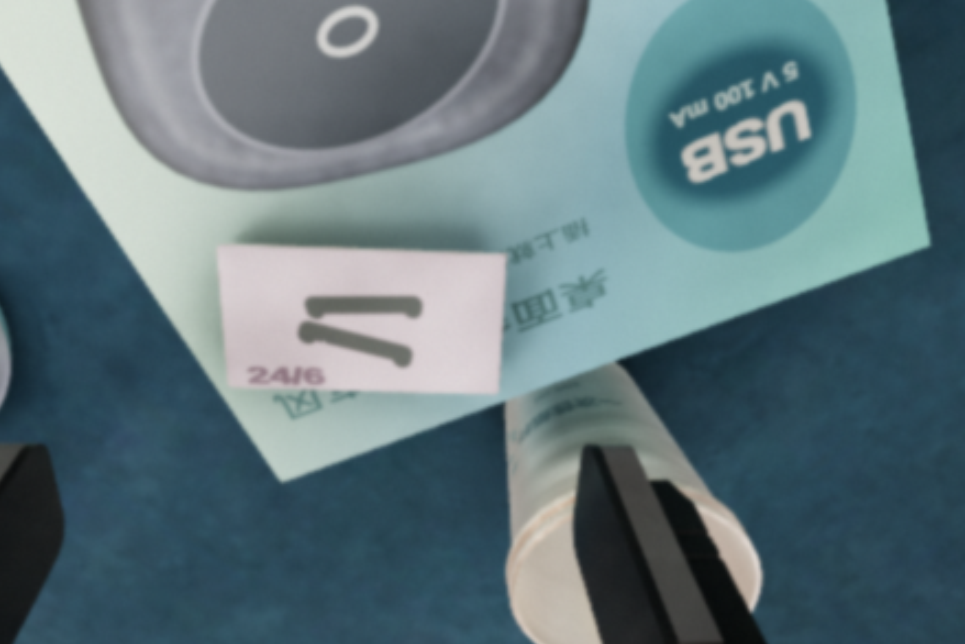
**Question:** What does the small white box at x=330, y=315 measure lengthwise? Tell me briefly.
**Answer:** Best guess, 58 millimetres.

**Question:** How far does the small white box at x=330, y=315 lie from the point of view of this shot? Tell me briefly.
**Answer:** I'd say 154 millimetres.

